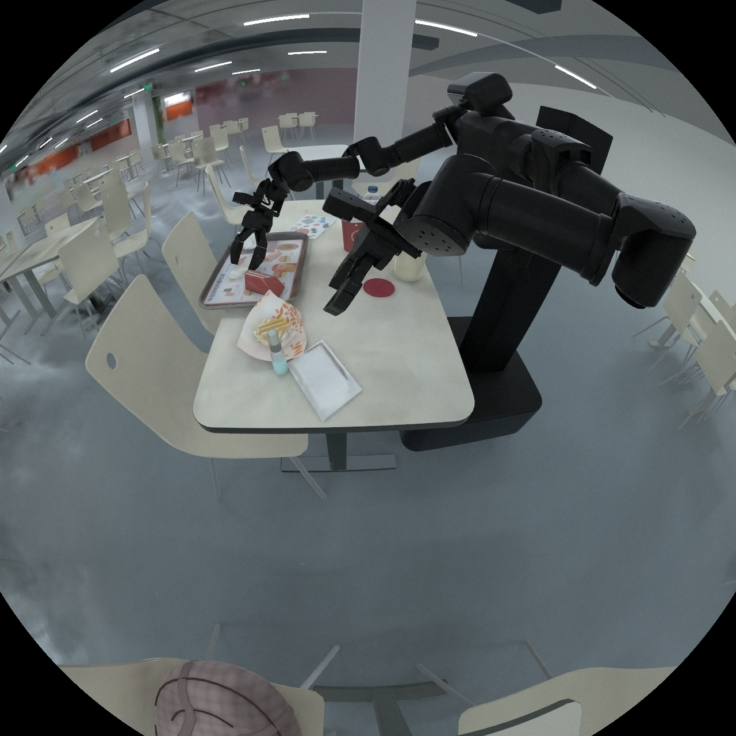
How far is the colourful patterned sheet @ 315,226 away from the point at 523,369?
Roughly 1084 mm in a straight line.
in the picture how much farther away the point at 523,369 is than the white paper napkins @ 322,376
The point at 523,369 sits 620 mm further back.
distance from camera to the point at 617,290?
About 275 mm from the camera.
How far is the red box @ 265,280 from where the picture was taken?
That's 733 mm.
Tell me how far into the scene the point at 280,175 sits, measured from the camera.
Roughly 769 mm.
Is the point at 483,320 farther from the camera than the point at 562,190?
yes
